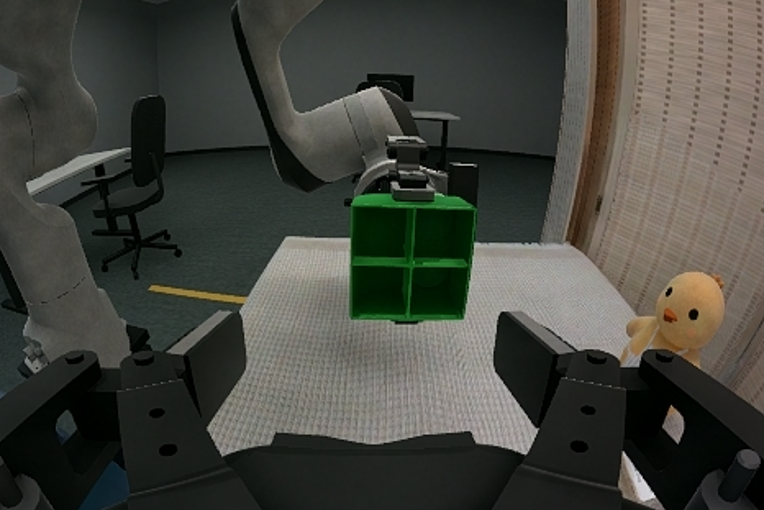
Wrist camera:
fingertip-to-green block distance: 4 inches.
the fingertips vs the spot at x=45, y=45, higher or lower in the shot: Lower.
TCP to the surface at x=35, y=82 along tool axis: 5 inches.
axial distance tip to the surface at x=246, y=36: 8 inches.
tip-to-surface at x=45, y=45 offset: 12 inches to the left; 8 inches up; 4 inches forward.
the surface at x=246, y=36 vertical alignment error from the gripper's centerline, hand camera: 8 inches up.
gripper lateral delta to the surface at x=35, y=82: 14 inches to the left.
